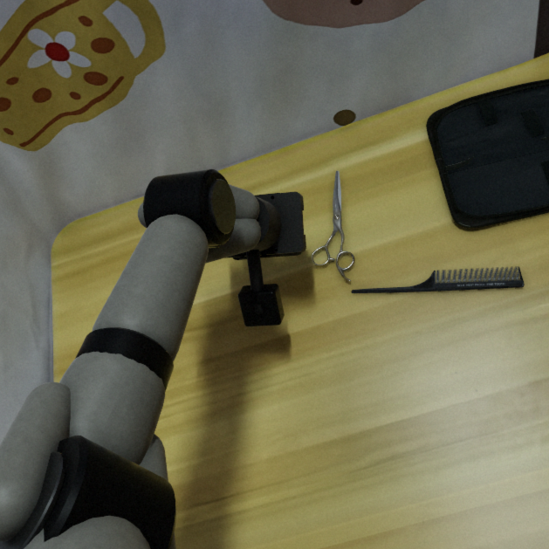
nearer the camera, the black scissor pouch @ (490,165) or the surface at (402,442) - The surface at (402,442)
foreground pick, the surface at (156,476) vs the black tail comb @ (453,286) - The surface at (156,476)
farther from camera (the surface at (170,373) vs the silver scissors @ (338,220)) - The silver scissors @ (338,220)
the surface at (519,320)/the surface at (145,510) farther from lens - The surface at (519,320)
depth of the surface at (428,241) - 0.775 m
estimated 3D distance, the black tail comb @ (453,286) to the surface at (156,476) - 0.469 m
